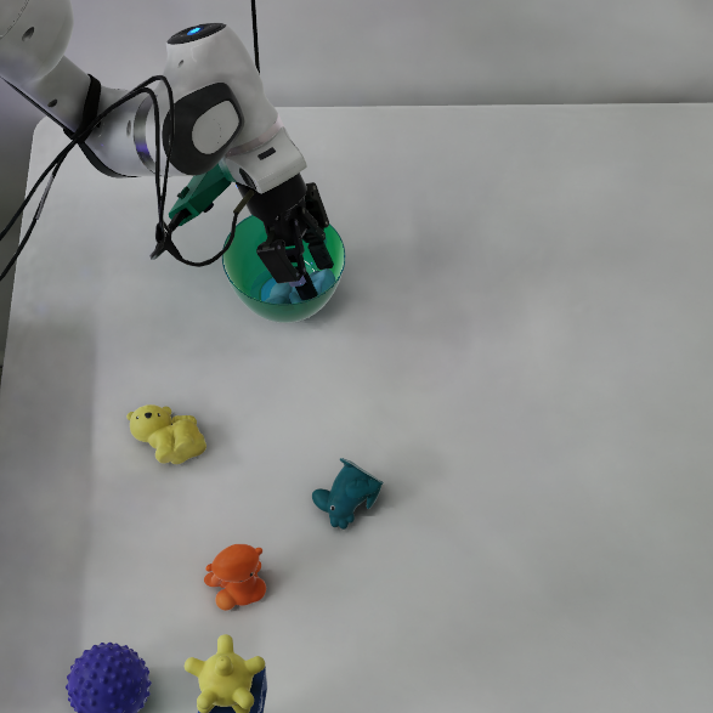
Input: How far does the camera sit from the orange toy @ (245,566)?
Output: around 5.0 ft
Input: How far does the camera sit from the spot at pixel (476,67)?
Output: around 6.3 ft
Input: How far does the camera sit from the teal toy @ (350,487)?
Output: around 5.2 ft
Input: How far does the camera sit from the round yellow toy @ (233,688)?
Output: around 4.1 ft
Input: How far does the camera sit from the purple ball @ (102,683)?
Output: around 4.7 ft
